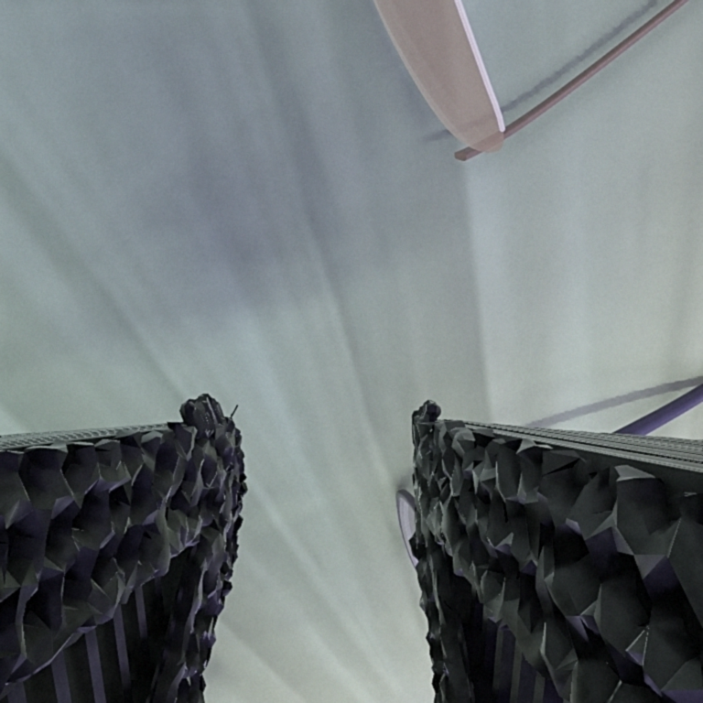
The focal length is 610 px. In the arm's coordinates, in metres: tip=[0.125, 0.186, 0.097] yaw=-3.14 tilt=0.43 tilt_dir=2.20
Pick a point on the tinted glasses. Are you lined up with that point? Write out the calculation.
Tinted glasses: at (431, 37)
Spot straight below the gripper: (256, 240)
Offset right in the image ≈ 0.029 m
Offset up in the image ≈ 0.047 m
Image right, in the arm's axes = (cos(yaw), sin(yaw)) = (cos(-3.14), sin(-3.14)) = (-1.000, -0.002)
Image up, in the arm's axes = (-sin(yaw), cos(yaw)) = (0.002, -1.000)
Move = offset right × image right + offset up × image up = 0.029 × (-1.000, -0.002) + 0.047 × (0.002, -1.000) = (-0.029, -0.047) m
Target = tip + move = (0.125, 0.186) + (-0.029, -0.047) = (0.096, 0.139) m
Distance to move = √((-0.029)² + (-0.047)²) = 0.055 m
Lined up (within 0.02 m)? 0.055 ≥ 0.02, so no
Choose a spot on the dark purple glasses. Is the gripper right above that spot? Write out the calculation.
Dark purple glasses: at (665, 416)
Spot straight below the gripper: (256, 240)
Offset right in the image ≈ 0.128 m
Offset up in the image ≈ -0.073 m
Image right, in the arm's axes = (cos(yaw), sin(yaw)) = (cos(-3.14), sin(-3.14)) = (-1.000, -0.002)
Image up, in the arm's axes = (-sin(yaw), cos(yaw)) = (0.002, -1.000)
Move = offset right × image right + offset up × image up = 0.128 × (-1.000, -0.002) + (-0.073) × (0.002, -1.000) = (-0.128, 0.073) m
Target = tip + move = (0.125, 0.186) + (-0.128, 0.073) = (-0.003, 0.259) m
Distance to move = √((-0.128)² + 0.073²) = 0.147 m
Lined up (within 0.02 m)? 0.147 ≥ 0.02, so no
